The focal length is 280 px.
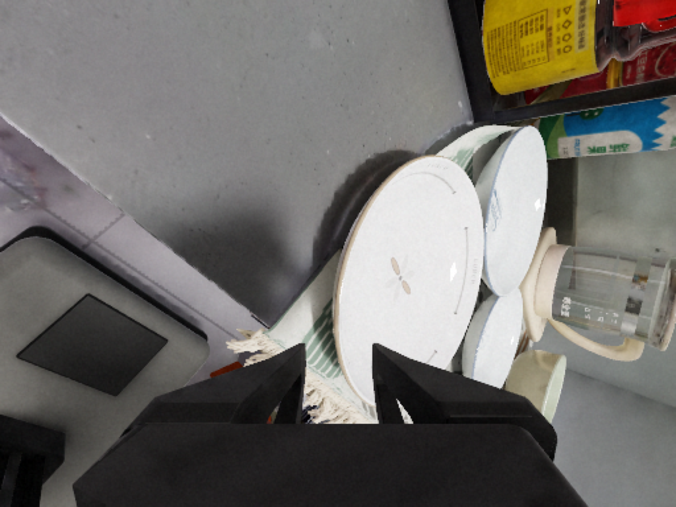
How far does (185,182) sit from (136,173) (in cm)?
1.8

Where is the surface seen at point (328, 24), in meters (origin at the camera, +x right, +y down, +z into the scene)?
(-0.006, -0.133, 0.164)

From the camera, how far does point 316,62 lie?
0.163m

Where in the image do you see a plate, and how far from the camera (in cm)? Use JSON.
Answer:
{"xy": [416, 230], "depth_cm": 24.4}

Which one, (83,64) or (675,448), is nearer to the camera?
(83,64)

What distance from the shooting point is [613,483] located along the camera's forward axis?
2.612 ft

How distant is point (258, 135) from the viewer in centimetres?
14.7

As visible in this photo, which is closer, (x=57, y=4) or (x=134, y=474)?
(x=134, y=474)

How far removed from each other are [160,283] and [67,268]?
0.292 metres

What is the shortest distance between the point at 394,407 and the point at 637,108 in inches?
17.43

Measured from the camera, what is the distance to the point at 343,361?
165mm

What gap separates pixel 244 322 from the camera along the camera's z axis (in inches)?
40.89

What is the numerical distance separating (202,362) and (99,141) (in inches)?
30.69

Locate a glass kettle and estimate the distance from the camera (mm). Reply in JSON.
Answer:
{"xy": [608, 296], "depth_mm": 431}

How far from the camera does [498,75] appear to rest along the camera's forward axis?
255mm

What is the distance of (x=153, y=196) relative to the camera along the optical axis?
121mm

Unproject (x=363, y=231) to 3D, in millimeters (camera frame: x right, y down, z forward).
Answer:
(18, -15, 197)

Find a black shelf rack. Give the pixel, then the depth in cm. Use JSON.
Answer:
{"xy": [470, 31], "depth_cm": 24.0}

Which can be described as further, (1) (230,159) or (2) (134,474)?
(1) (230,159)

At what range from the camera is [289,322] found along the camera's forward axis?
6.97 inches
